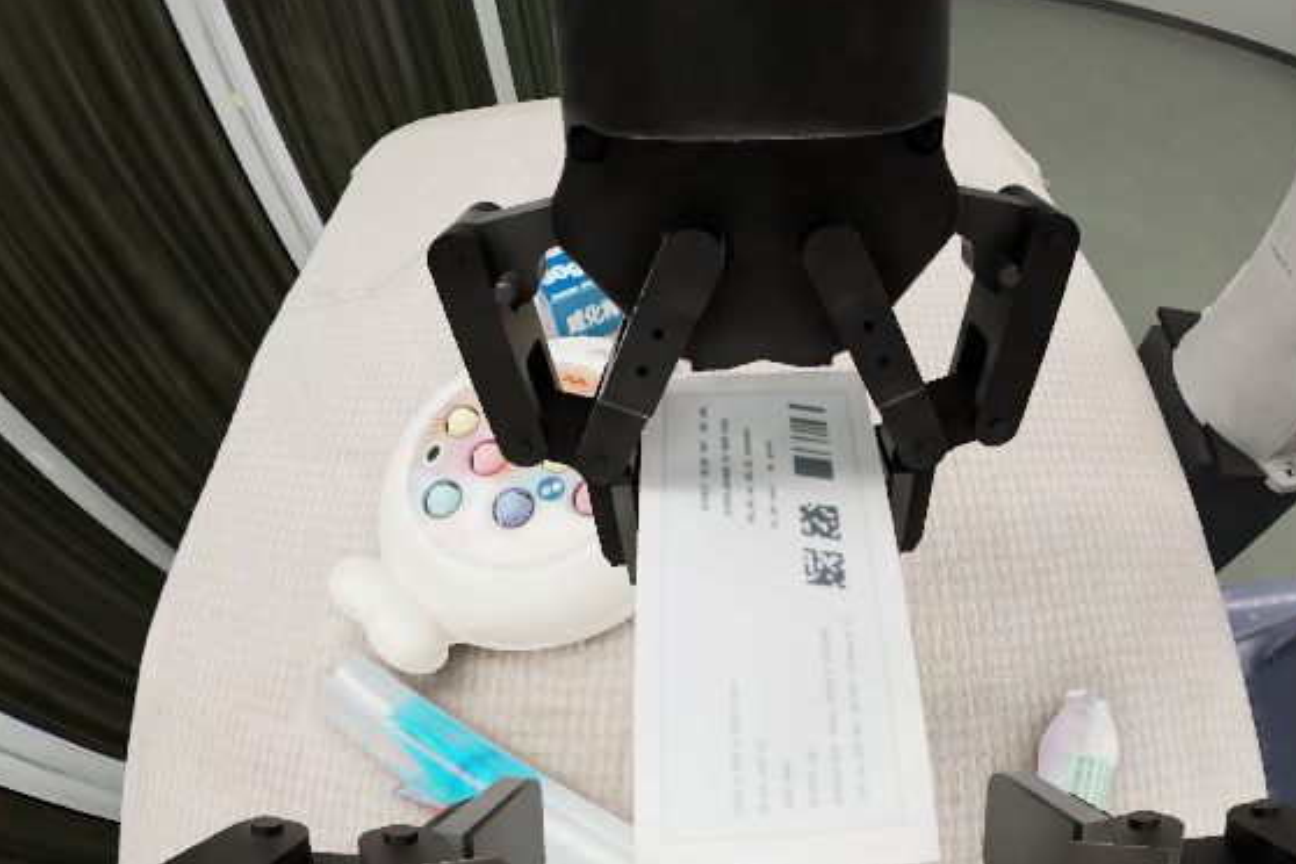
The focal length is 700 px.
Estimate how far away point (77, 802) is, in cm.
47.6
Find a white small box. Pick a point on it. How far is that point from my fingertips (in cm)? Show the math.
Where the fingertips would meet: at (766, 824), depth ≈ 12.6 cm
White small box: at (732, 567), depth ≈ 15.9 cm
Forward = object depth − fingertip depth = 15.9 − 12.6 = 3.3 cm
Right of the fingertips ≈ -0.7 cm
Down from the fingertips ≈ -4.8 cm
Total distance = √(forward² + right² + down²) = √(3.3² + (-0.7)² + (-4.8)²) = 5.9 cm
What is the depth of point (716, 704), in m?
0.142
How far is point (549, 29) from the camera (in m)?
1.139
